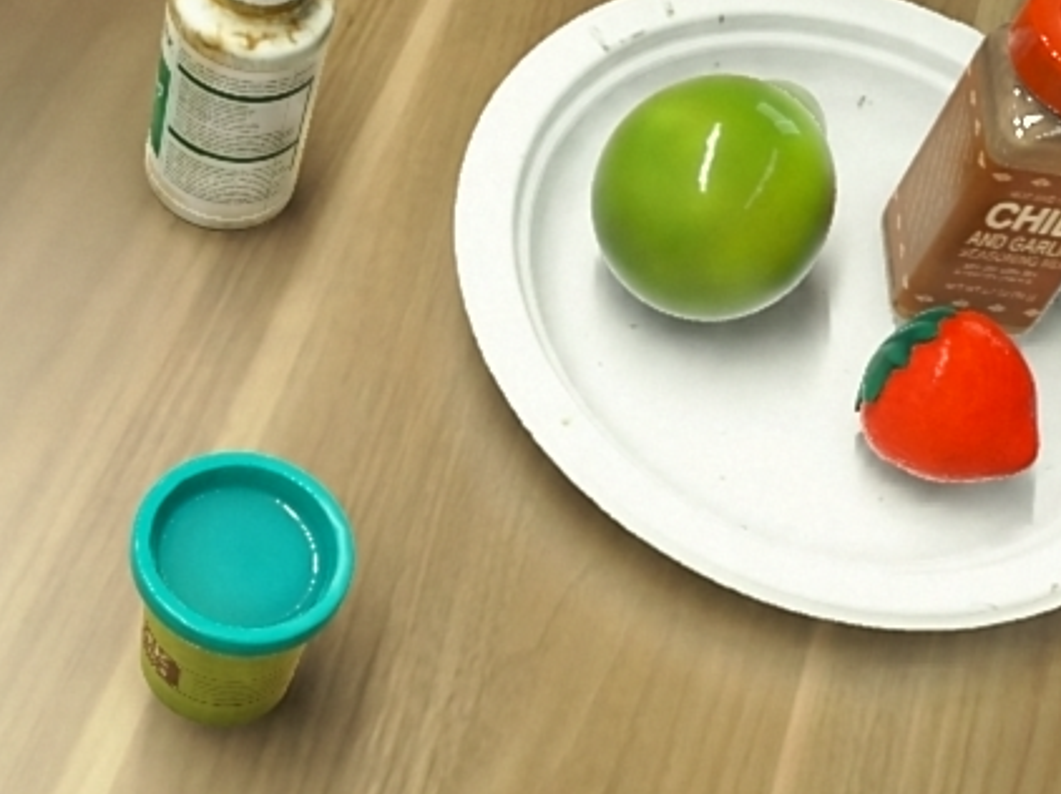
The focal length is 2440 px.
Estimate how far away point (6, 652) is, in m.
0.588
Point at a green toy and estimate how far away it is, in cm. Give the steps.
Position in the image: (730, 229)
Edge pixels: (714, 72), (714, 321)
Size in pixels = 321 − 72 = 249 px
Real size ≈ 6.5 cm
Depth = focal length × real size / size in pixels = 2440 × 6.5 / 249 = 63.7 cm
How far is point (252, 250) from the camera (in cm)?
66.2
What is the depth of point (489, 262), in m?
0.646
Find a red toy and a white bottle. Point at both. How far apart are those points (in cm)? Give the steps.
Red toy: at (971, 423), depth ≈ 62.9 cm
White bottle: at (194, 157), depth ≈ 63.6 cm
Gap in the image plane ≈ 21.3 cm
Depth gap = 63.6 − 62.9 = 0.7 cm
Straight-line distance = √(gap in the image plane² + depth gap²) = √(21.3² + 0.7²) = 21.3 cm
